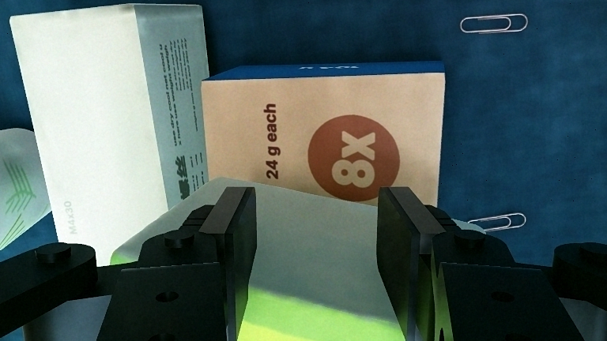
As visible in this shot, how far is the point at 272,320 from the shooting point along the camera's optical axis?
0.383ft

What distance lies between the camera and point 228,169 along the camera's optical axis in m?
0.220

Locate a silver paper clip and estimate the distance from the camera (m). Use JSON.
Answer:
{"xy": [488, 16], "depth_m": 0.228}

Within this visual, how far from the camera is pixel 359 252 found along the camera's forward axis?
0.140 m

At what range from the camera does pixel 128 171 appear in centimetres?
21.8

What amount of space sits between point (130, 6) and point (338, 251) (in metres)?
0.126

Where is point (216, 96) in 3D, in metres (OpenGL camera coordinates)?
(-0.035, 0.030, -0.210)

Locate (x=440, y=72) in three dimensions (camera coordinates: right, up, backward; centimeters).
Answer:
(5.1, 3.6, -19.2)

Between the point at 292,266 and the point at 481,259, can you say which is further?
the point at 292,266

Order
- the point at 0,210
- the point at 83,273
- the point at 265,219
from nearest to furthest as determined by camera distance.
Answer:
the point at 83,273 < the point at 265,219 < the point at 0,210

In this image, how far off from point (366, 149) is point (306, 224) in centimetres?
6.2

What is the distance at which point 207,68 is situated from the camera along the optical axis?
25.8 cm

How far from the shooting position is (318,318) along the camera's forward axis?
0.115m

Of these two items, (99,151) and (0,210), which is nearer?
(99,151)

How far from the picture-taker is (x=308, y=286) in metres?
0.120

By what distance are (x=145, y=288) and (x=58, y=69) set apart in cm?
17.7

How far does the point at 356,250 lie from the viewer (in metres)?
0.142

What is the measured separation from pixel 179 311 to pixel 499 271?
3.8 centimetres
